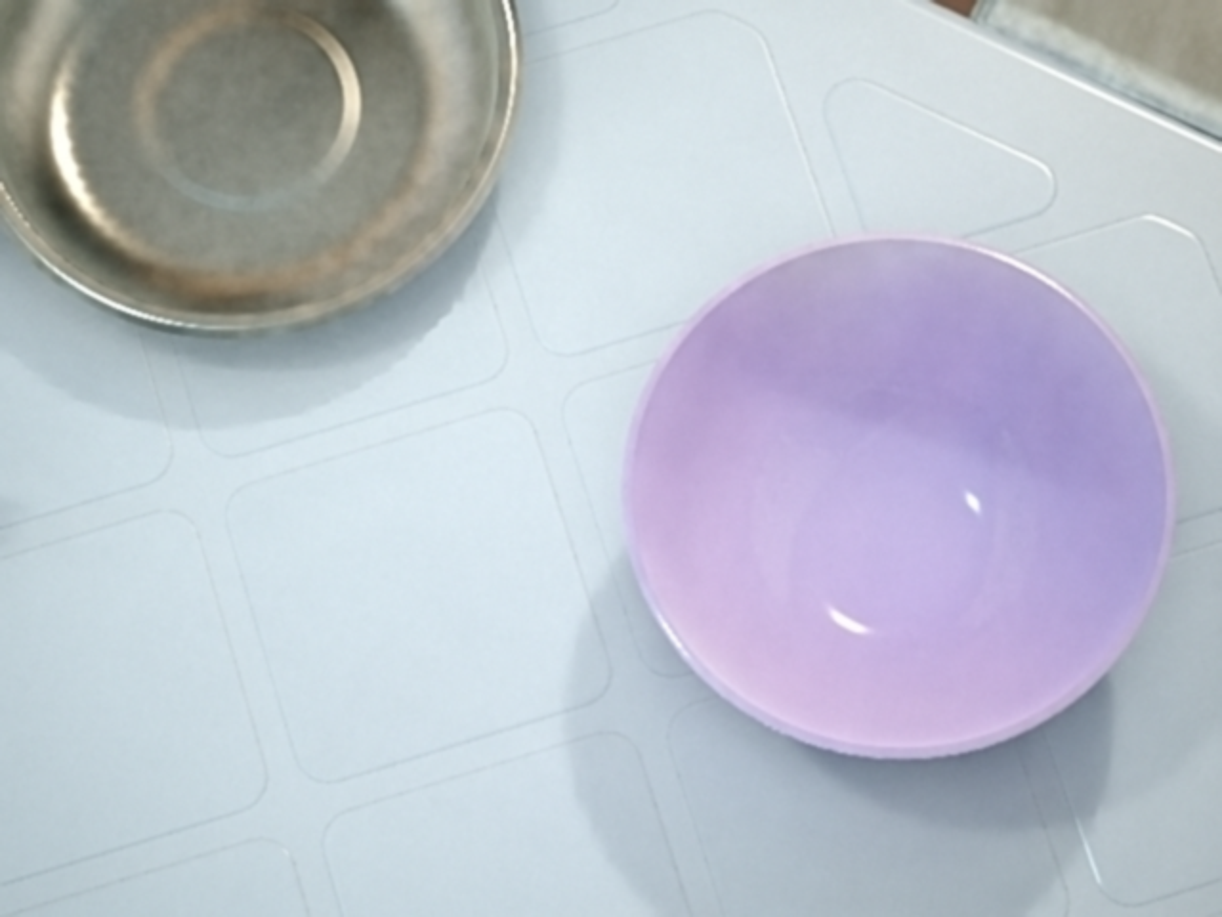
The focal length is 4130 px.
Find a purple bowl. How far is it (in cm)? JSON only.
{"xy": [898, 495], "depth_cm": 119.7}
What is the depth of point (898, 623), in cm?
118.5
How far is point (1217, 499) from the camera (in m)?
1.201
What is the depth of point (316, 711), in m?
1.188
